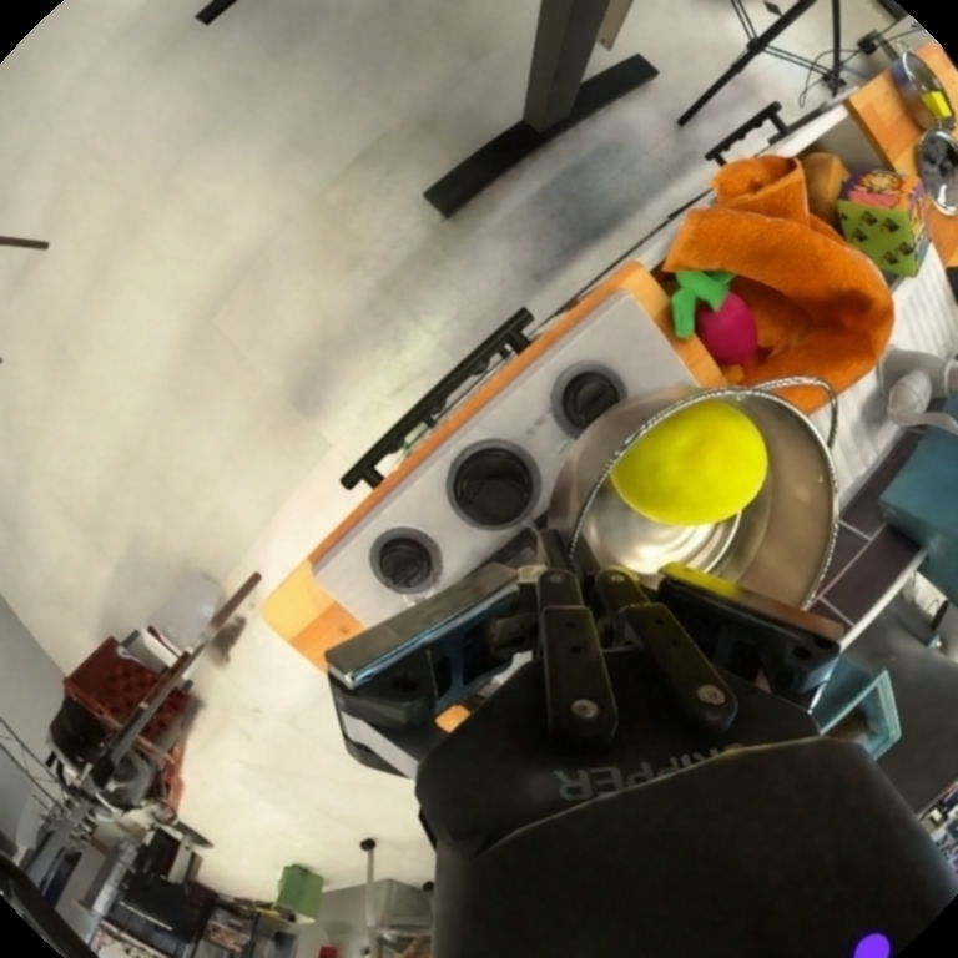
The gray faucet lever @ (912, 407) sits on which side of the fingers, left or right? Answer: right
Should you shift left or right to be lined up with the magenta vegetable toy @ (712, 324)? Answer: right
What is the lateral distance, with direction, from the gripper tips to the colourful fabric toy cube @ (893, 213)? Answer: 31.6 cm right
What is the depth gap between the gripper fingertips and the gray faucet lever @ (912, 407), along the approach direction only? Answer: about 6.3 cm
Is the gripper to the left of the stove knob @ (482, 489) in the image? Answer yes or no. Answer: no
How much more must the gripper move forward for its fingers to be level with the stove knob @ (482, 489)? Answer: about 8.5 cm
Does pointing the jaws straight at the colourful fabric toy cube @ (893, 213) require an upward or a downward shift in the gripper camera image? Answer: up
